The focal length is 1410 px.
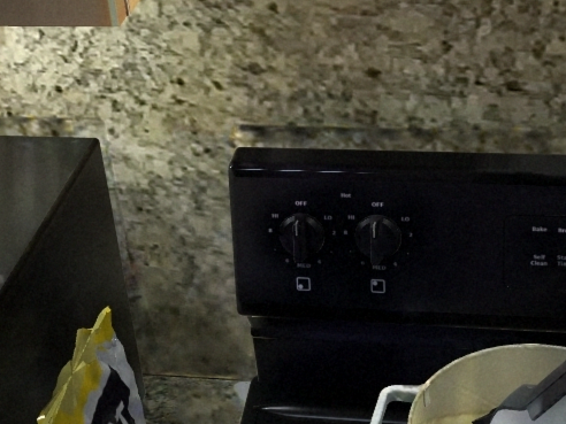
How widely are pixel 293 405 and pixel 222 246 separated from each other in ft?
0.611

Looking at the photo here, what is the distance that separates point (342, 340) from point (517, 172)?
10.59 inches

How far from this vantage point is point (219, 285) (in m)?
1.526

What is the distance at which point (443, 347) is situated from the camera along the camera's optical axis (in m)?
1.401

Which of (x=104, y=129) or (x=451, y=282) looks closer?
(x=451, y=282)

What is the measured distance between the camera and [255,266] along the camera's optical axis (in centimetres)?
135.6

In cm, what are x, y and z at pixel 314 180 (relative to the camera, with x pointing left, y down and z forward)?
(-3.0, -2.9, 131.2)

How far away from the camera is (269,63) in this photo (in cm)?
136.4

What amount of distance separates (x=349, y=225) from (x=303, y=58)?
0.170 m

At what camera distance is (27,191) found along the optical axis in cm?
131.1

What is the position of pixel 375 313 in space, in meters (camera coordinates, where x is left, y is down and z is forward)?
(-0.089, 0.097, 1.348)

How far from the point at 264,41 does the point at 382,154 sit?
0.160 meters

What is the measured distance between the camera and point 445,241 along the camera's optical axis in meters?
1.306

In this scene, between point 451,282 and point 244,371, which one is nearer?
point 451,282

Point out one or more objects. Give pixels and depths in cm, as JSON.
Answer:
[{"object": "burner knob", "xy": [384, 239], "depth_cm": 130.7}]

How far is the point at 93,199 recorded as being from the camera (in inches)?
54.24

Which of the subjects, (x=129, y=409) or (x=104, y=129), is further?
(x=104, y=129)

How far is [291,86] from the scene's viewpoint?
137.3 centimetres
